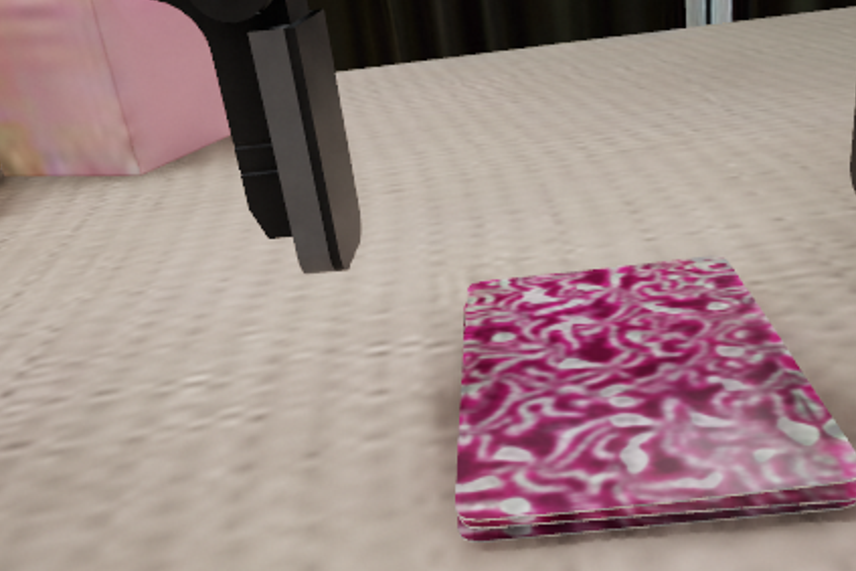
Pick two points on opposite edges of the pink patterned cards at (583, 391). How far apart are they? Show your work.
Actual size ≈ 5.8 cm
Edge pixels: (459, 405), (799, 367)
Size in pixels = sqrt((799 - 459)^2 + (405 - 367)^2) = 342 px
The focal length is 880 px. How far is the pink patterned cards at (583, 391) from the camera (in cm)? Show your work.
Depth = focal length * actual size / size in pixels = 880 * 5.8 / 342 = 14.9 cm
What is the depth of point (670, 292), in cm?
18.4
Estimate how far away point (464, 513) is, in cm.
12.5
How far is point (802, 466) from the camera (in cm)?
12.6
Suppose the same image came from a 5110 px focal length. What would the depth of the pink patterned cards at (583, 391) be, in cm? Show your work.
Depth = focal length * actual size / size in pixels = 5110 * 5.8 / 342 = 86.7 cm
